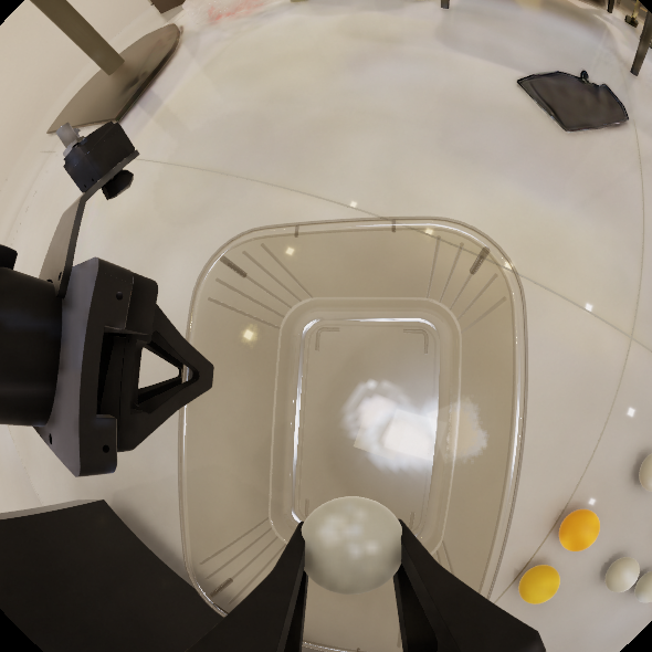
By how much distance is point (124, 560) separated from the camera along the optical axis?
0.679 feet

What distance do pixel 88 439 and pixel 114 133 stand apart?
0.123 meters

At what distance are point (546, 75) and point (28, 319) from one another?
1.929 feet

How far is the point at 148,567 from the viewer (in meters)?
0.219

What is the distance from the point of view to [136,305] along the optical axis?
8.6cm

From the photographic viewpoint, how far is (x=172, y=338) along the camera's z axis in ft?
0.434

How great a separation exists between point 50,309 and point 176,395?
7.8 centimetres

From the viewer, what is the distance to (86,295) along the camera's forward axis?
6.8 centimetres

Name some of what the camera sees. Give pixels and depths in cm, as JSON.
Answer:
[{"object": "yellow ball", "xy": [548, 581], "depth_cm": 14.4}]

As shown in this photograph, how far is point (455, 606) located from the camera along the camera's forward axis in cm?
4.8

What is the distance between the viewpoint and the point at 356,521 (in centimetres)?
8.6

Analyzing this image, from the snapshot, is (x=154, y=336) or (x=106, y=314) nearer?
(x=106, y=314)

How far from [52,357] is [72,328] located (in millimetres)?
14

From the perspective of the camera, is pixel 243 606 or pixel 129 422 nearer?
pixel 243 606

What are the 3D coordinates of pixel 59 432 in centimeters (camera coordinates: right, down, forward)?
(-8.5, 3.5, 6.6)

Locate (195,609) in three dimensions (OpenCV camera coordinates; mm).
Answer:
(-135, 291, 194)

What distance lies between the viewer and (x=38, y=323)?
66mm

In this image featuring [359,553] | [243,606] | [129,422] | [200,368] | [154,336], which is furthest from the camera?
[200,368]
